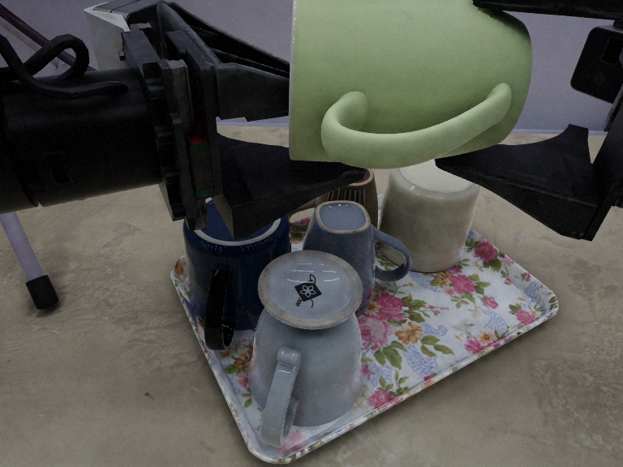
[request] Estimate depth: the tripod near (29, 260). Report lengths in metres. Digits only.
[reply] 0.376
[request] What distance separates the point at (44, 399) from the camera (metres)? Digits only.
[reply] 0.320
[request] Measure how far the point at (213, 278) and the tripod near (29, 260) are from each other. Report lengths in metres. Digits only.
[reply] 0.177
